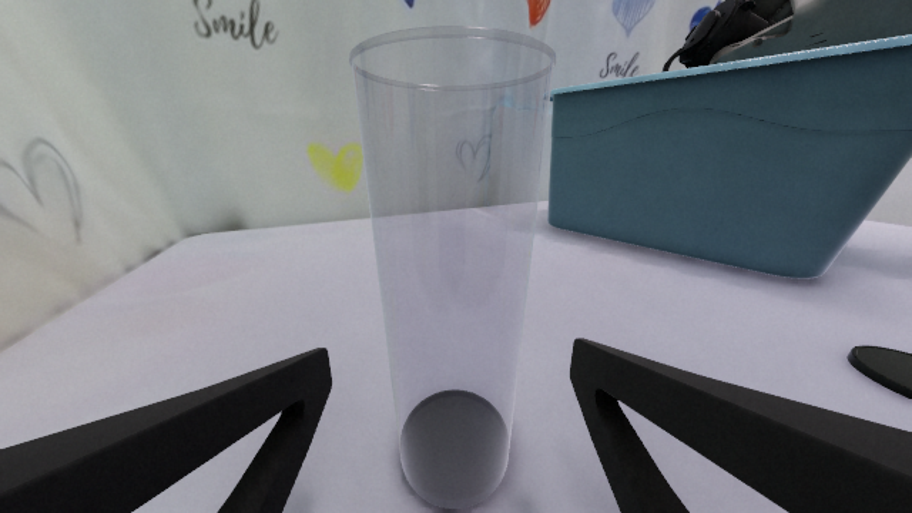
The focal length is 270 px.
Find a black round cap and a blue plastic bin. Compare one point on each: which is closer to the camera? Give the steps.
Black round cap: at (874, 364), depth: about 14.9 cm
Blue plastic bin: at (667, 178), depth: about 28.9 cm
Compare the depths: 14.9 < 28.9
Closer: black round cap
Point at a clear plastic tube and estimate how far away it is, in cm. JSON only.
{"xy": [468, 97], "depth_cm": 4.6}
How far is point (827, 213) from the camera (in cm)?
22.2
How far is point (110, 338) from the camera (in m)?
0.178
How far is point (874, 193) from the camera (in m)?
0.210
